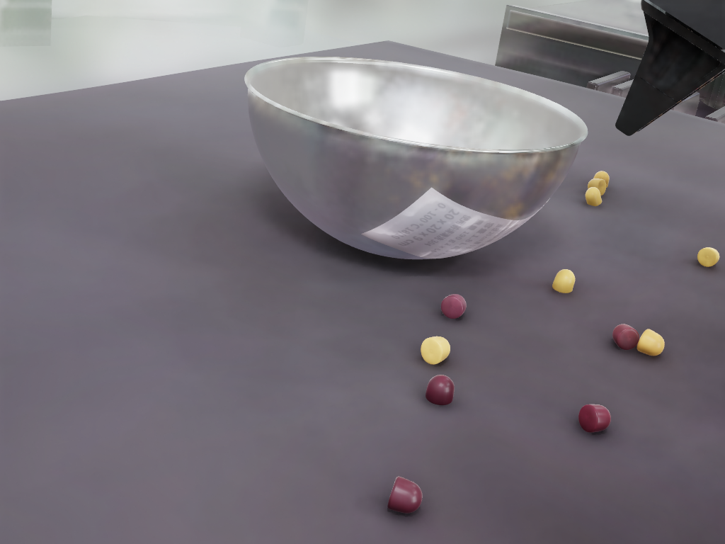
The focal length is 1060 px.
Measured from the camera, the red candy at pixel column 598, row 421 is 48 centimetres away.
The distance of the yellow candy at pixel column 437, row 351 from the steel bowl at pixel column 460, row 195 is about 10 centimetres.
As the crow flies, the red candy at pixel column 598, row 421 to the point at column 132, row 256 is 28 centimetres.
